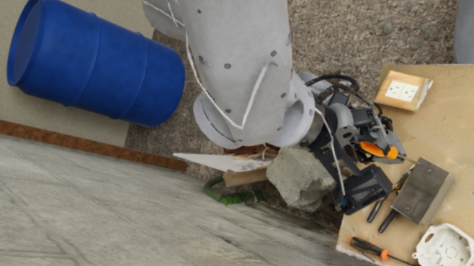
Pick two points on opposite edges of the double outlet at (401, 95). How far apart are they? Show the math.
Actual size ≈ 7.1 cm
Opposite edges: (399, 108), (407, 74)
Apparent size = √((407 − 399)² + (108 − 74)²) = 35 px
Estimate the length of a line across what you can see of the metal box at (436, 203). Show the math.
Actual size ≈ 10.0 cm
Opposite edges: (424, 223), (453, 176)
Apparent size = √((453 − 424)² + (223 − 176)²) = 55 px
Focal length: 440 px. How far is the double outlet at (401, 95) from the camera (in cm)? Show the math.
Distance from the camera = focal length × actual size / apparent size = 440 × 7.1 / 35 = 89.3 cm
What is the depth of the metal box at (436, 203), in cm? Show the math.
Distance from the camera = focal length × actual size / apparent size = 440 × 10.0 / 55 = 80.0 cm
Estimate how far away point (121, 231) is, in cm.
84.5
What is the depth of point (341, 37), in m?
2.030
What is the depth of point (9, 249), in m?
0.589
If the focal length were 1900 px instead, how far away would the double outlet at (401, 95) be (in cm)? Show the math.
Distance from the camera = focal length × actual size / apparent size = 1900 × 7.1 / 35 = 385.4 cm
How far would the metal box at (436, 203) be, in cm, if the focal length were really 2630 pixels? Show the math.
Distance from the camera = focal length × actual size / apparent size = 2630 × 10.0 / 55 = 478.2 cm
